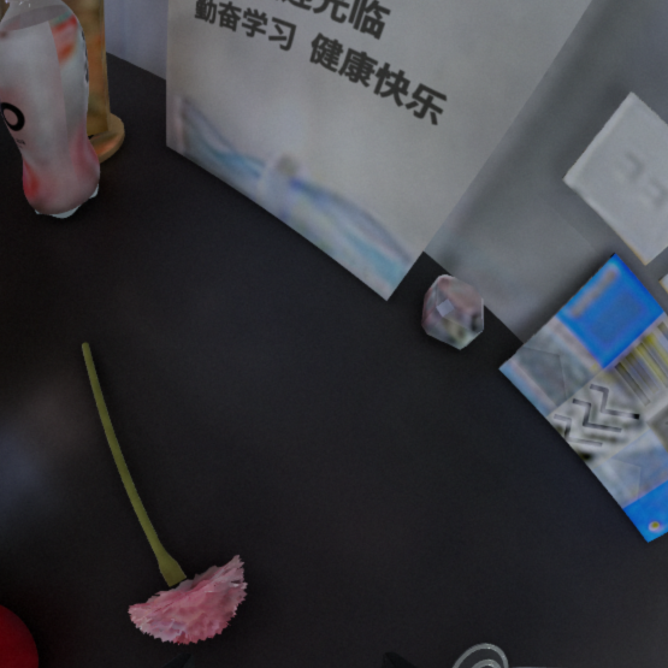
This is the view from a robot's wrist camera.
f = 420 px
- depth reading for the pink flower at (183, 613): 14.2cm
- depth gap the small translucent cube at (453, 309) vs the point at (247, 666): 12.3cm
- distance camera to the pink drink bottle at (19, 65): 16.2cm
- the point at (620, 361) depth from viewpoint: 27.3cm
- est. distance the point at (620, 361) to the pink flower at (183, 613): 33.2cm
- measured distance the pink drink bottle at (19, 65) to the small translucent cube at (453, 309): 33.2cm
